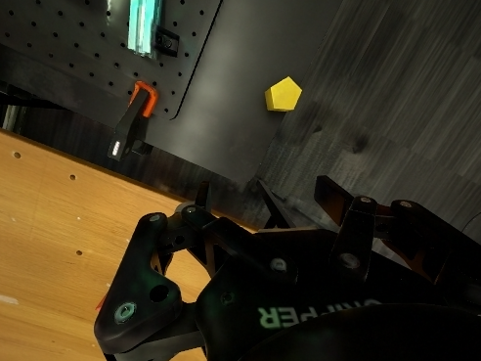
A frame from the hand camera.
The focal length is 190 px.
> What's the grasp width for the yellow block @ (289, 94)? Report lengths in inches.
1.9 in
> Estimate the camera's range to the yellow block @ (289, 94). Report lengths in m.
0.242 m
